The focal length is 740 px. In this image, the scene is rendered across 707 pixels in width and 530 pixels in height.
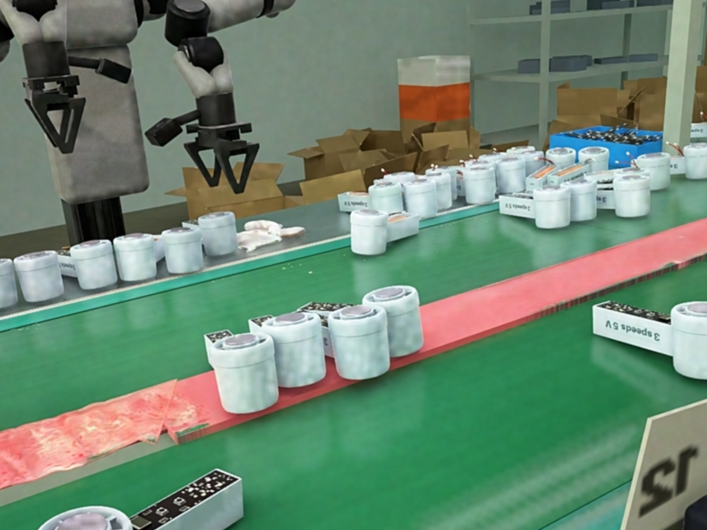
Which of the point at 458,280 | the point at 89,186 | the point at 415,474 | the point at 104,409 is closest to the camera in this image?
the point at 415,474

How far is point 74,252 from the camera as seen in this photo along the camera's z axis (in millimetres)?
1028

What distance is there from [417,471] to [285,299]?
0.428 meters

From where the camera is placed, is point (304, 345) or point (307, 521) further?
point (304, 345)

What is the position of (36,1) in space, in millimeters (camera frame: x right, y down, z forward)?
(-425, -353, 989)

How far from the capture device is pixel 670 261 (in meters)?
0.994

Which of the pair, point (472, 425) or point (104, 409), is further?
point (104, 409)

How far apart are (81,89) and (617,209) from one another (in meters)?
0.962

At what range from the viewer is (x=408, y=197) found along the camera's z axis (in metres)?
1.300

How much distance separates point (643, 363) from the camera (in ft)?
2.417

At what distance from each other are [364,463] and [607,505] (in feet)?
0.610

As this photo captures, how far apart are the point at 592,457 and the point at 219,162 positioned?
0.695m

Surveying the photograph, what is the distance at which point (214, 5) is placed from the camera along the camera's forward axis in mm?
1133

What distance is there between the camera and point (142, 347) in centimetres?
84.7

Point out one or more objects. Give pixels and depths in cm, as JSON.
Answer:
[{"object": "light blue handheld fan", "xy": [220, 234], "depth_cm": 115.1}, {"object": "red strip", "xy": [88, 434], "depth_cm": 64.7}]

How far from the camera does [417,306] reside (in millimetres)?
751

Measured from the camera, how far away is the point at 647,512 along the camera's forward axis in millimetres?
311

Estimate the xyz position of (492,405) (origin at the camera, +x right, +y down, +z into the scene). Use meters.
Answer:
(0.126, 0.128, 0.674)
